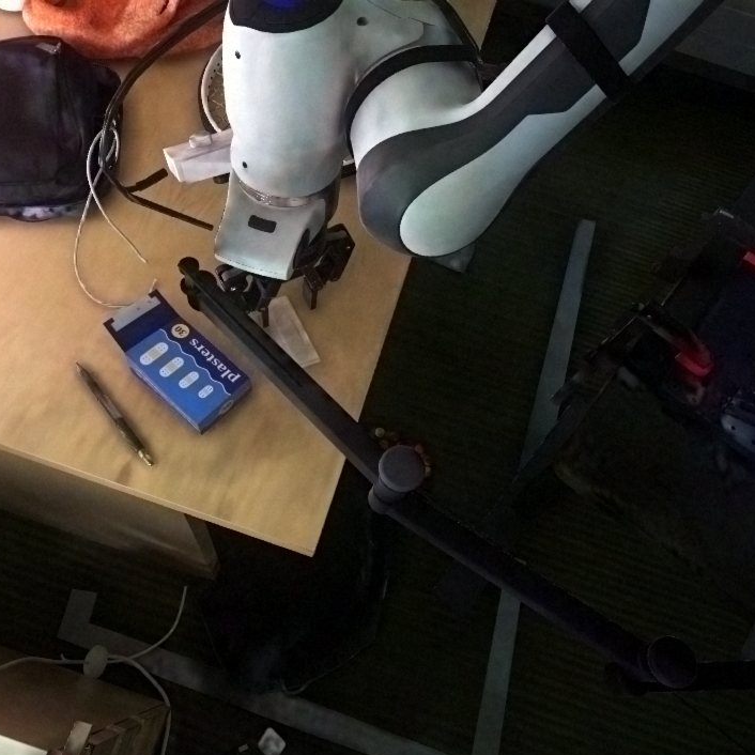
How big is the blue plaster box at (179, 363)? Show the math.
Actual size ≈ 14.8 cm
Edge pixels: (120, 308), (229, 411)
Apparent size = √((229 − 120)² + (411 − 308)²) = 150 px
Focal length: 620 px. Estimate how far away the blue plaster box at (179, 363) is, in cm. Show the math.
Depth = focal length × actual size ÷ apparent size = 620 × 14.8 ÷ 150 = 61.2 cm
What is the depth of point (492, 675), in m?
1.294
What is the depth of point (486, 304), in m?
1.667
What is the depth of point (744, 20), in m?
1.781
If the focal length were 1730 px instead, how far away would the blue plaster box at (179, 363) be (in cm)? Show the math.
Depth = focal length × actual size ÷ apparent size = 1730 × 14.8 ÷ 150 = 170.7 cm
